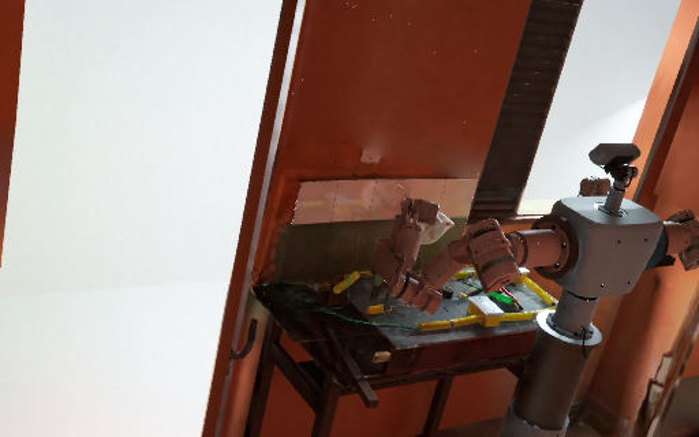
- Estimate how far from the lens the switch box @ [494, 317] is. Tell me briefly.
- 2.82 m, roughly.
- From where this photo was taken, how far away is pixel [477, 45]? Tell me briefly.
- Roughly 3.01 m.
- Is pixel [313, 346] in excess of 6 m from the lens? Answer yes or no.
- no
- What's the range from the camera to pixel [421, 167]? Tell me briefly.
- 3.12 m, roughly.
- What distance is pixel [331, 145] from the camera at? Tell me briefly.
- Looks like 2.88 m.
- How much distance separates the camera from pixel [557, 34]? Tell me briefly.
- Pixel [557, 34] sits about 3.19 m away.
